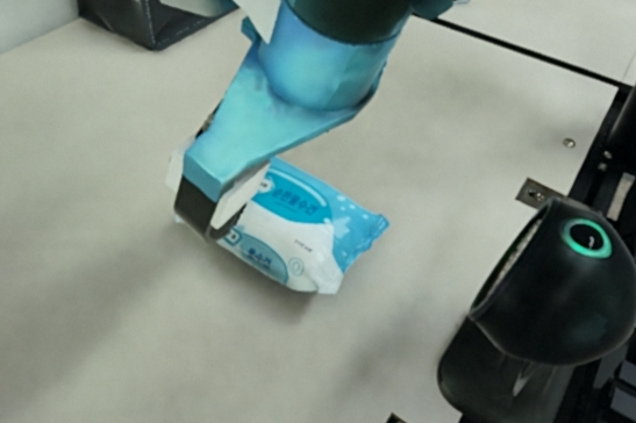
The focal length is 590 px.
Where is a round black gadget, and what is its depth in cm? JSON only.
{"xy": [542, 307], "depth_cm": 30.5}
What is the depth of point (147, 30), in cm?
66.6
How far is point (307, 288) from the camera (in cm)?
42.3
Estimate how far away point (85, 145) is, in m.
0.560
